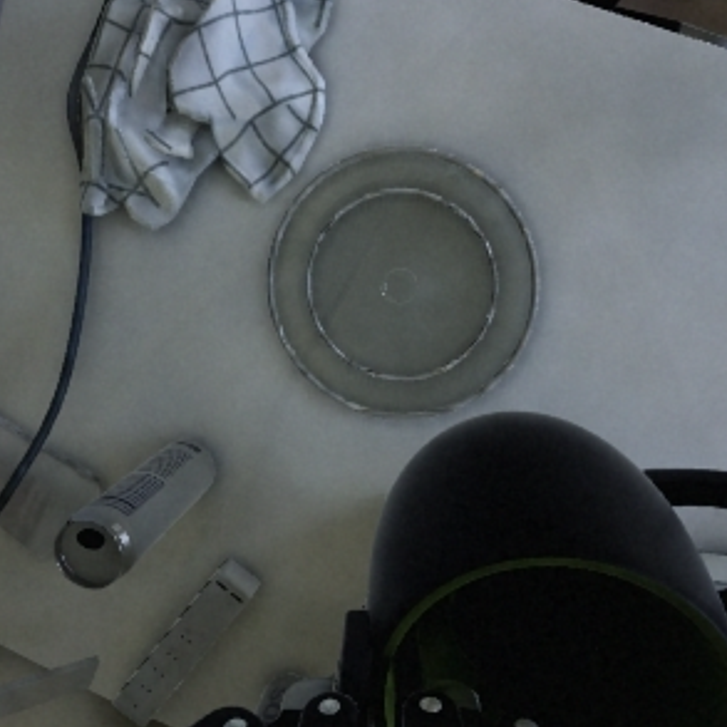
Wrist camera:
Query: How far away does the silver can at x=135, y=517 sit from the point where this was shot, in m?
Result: approx. 0.416 m
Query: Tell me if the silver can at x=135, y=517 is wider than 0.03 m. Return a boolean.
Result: true
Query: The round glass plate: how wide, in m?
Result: approx. 0.231 m
